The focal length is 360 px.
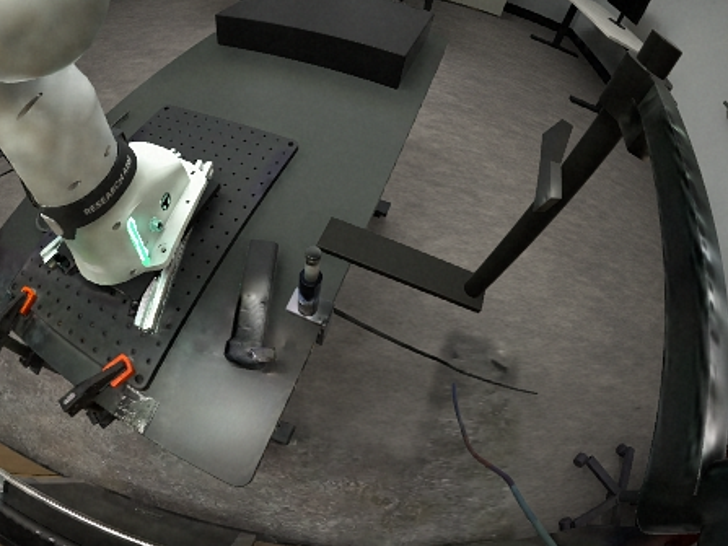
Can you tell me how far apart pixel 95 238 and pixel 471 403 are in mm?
1244

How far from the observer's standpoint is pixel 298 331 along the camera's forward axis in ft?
1.449

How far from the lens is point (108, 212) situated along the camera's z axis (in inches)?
12.29

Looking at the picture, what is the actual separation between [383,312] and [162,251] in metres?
1.005

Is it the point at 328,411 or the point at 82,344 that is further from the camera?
the point at 328,411

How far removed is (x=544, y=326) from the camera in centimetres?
143.0

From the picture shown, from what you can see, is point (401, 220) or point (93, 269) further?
point (401, 220)

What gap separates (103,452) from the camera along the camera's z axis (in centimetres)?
90.8

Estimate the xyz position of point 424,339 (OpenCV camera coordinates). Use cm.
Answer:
(22.3, 24.6, 131.9)

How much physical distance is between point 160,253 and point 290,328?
0.190 metres

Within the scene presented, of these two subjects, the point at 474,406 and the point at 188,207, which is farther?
the point at 474,406

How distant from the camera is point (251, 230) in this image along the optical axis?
50.0 centimetres

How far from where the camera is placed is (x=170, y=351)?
1.305 feet

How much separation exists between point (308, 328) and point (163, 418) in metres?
0.212

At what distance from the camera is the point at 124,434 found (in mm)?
959

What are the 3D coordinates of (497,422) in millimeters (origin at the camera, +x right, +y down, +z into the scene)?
(493, 550, 1204)

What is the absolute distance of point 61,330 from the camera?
362mm

